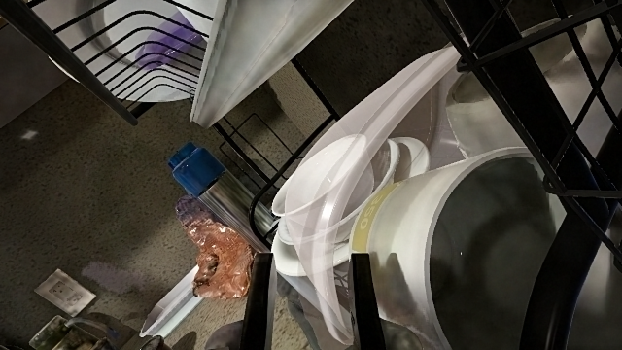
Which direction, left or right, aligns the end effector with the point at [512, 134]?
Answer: right
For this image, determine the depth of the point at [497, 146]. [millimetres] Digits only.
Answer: 176
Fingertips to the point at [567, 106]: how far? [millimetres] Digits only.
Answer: 149
